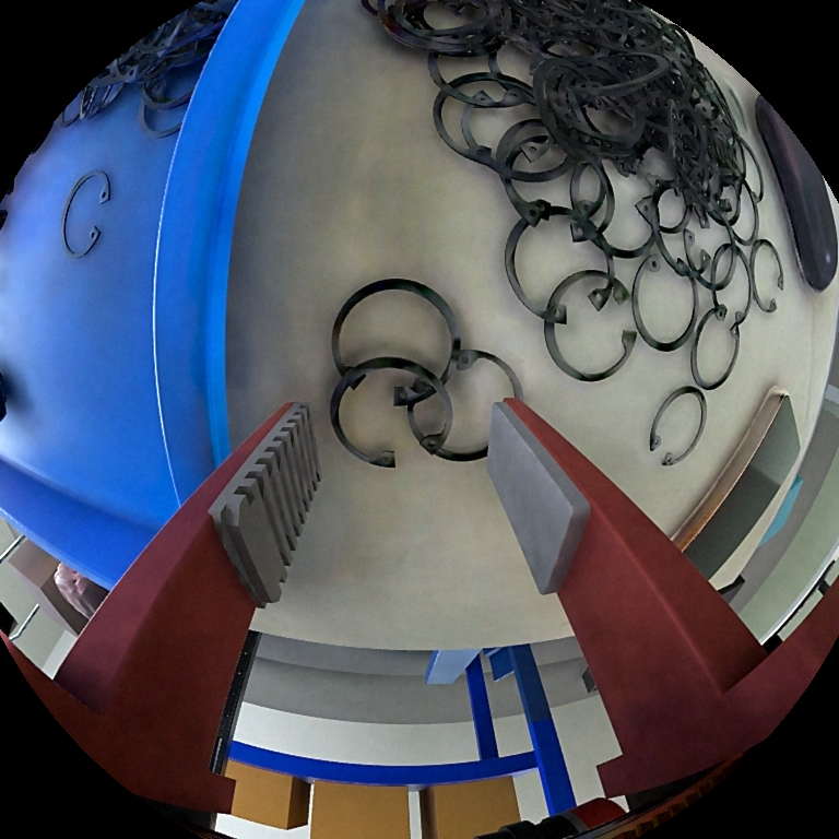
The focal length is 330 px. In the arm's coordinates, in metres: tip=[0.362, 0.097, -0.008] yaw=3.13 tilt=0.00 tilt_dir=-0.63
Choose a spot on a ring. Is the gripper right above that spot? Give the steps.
Ring: at (435, 447)
Where the gripper would land: (402, 408)
Offset right in the picture ≈ 0.009 m
Offset up in the picture ≈ -0.011 m
Picture right, in the arm's axes = (cos(yaw), sin(yaw)) = (cos(3.13), sin(3.13)) = (-1.000, 0.012)
Picture up, in the arm's axes = (-sin(yaw), cos(yaw)) = (-0.012, -1.000)
Move = offset right × picture right + offset up × picture up = 0.009 × (-1.000, 0.012) + (-0.011) × (-0.012, -1.000) = (-0.009, 0.011) m
New position = tip + move = (0.362, 0.097) + (-0.009, 0.011) = (0.353, 0.108) m
Distance to move = √((-0.009)² + 0.011²) = 0.014 m
Lined up (within 0.02 m)? 0.014 < 0.02, so yes
